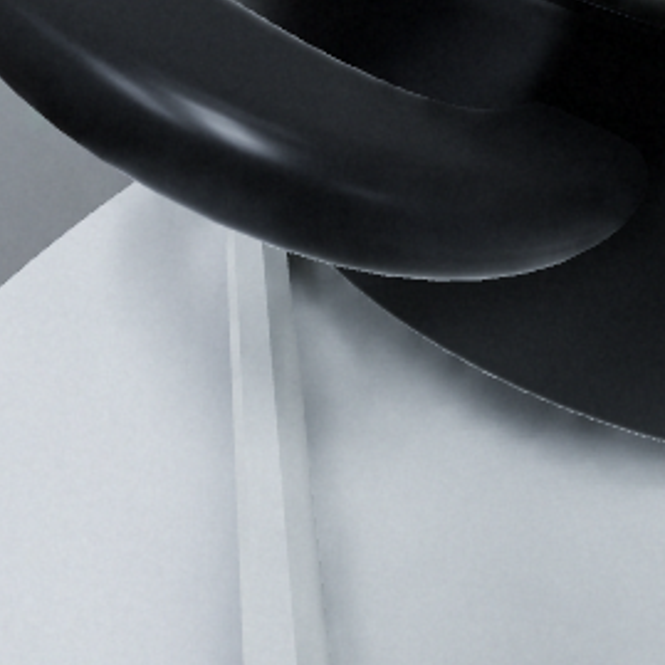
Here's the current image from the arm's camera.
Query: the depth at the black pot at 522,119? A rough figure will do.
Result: 0.09 metres.
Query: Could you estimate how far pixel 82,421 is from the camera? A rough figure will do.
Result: 0.17 metres.
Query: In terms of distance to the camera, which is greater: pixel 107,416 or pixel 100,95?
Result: Pixel 107,416.
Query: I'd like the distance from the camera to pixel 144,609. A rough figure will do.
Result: 0.14 metres.
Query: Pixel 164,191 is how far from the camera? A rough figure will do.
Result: 0.07 metres.
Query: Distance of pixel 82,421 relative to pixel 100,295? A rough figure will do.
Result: 0.04 metres.
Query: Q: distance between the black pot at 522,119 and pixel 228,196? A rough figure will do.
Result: 0.04 metres.
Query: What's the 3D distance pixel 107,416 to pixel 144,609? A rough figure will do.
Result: 0.05 metres.
